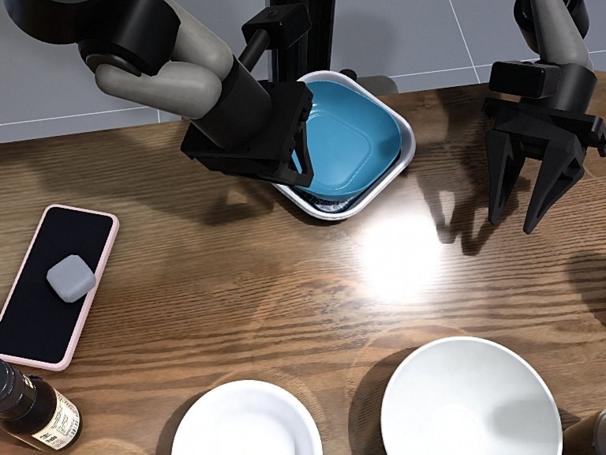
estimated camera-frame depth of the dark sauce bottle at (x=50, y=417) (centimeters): 51
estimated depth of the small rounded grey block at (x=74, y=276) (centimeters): 62
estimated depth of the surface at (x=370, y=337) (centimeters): 63
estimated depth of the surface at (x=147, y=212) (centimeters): 69
